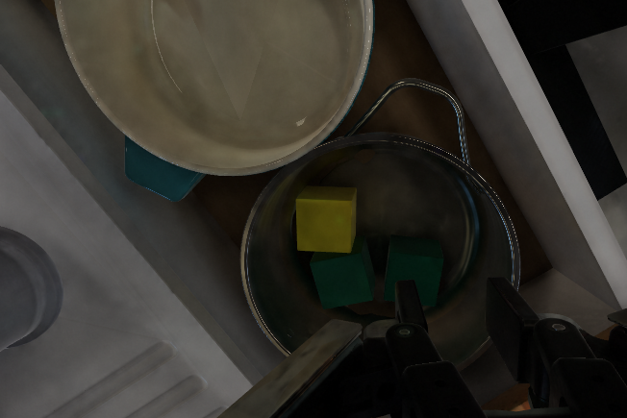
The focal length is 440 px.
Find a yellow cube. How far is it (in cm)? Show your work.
Pixel: (313, 228)
Edge pixels: (296, 218), (355, 219)
Apparent size = sqrt((355 - 296)^2 + (219 - 218)^2) = 59 px
Physical size: about 3.3 cm
Depth = focal length * physical size / apparent size = 440 * 3.3 / 59 = 24.6 cm
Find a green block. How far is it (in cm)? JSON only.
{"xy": [340, 278], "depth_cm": 24.2}
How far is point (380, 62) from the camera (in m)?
0.235
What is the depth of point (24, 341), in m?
0.163
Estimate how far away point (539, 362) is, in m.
0.125
